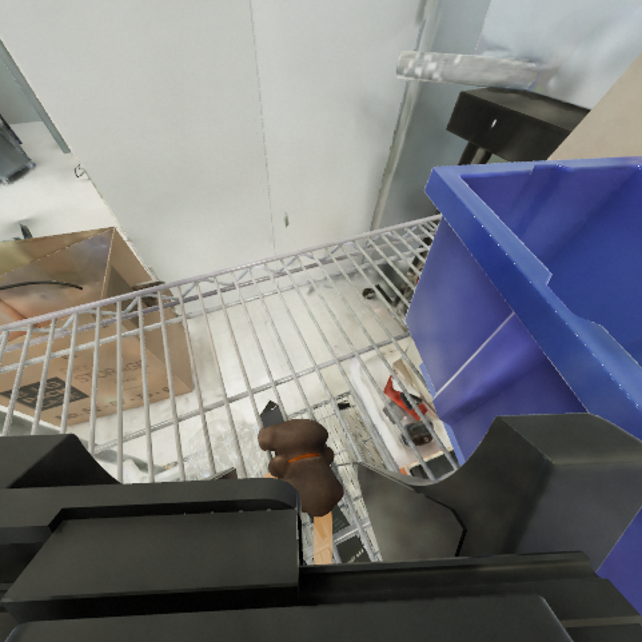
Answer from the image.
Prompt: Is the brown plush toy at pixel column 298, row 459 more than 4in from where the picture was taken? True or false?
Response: true

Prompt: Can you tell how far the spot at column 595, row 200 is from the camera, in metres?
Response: approx. 0.189m

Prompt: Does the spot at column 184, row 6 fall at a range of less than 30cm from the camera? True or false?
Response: false

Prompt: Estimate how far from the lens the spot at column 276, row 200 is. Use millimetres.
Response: approx. 917mm

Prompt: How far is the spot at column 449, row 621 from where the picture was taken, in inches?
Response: approx. 0.9in

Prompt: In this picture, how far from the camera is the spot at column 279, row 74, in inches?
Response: approx. 26.7in

